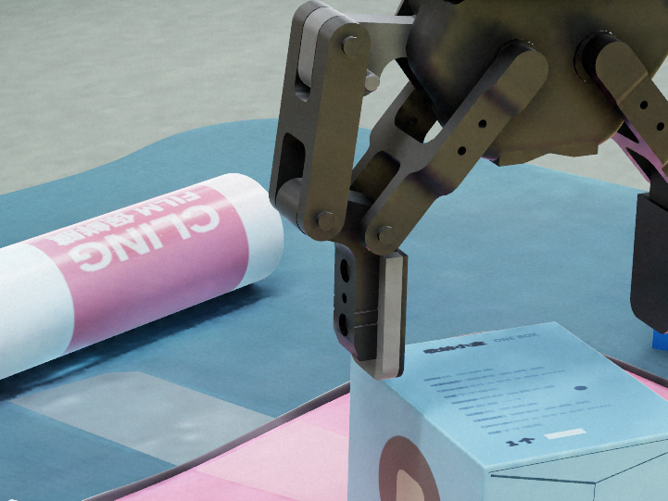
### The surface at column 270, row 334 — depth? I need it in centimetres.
92.4

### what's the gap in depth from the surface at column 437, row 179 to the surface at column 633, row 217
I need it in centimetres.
43.1

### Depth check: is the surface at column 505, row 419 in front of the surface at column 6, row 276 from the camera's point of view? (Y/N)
Y

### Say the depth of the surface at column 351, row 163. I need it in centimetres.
62.5

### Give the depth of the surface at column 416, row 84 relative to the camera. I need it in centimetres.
64.5

